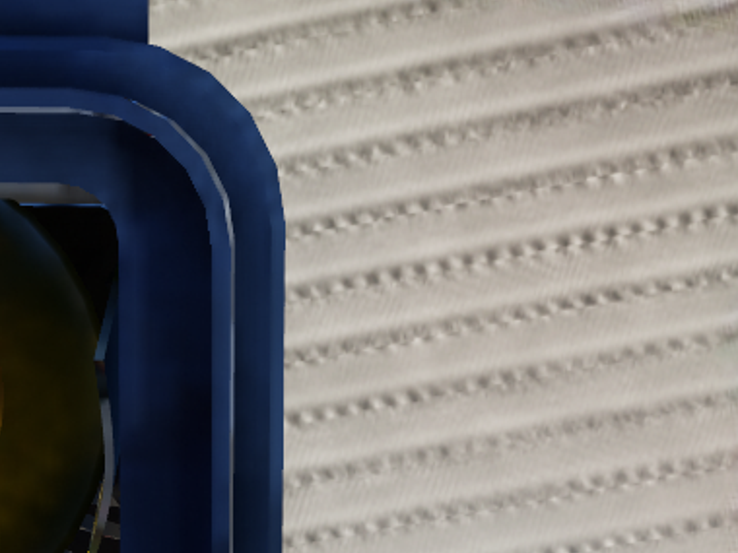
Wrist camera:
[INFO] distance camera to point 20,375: 18.5 cm.
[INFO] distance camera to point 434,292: 26.6 cm.
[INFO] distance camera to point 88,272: 21.9 cm.
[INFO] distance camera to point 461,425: 26.8 cm.
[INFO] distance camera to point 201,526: 14.5 cm.
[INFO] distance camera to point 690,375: 27.1 cm.
